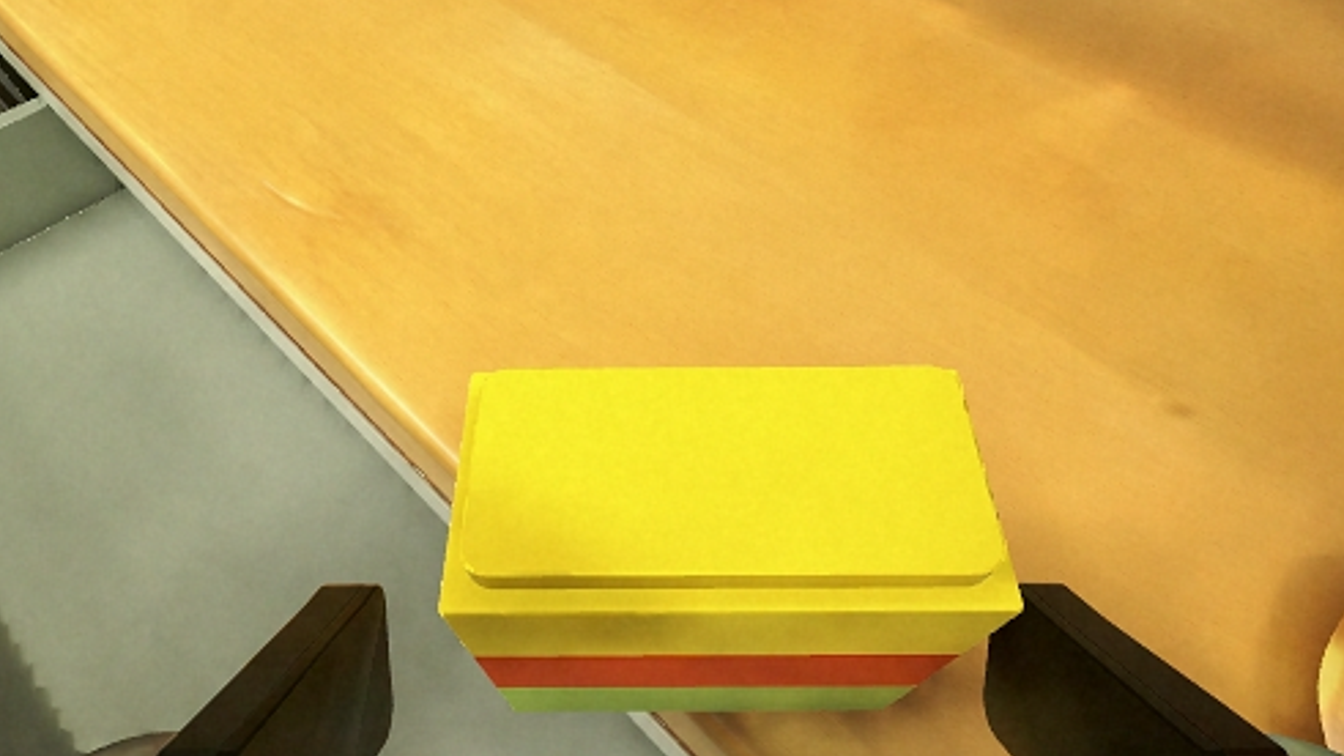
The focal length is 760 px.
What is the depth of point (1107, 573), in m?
0.143
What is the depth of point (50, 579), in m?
0.305
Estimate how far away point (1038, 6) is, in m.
0.245
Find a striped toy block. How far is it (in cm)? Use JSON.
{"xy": [625, 664], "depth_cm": 10.2}
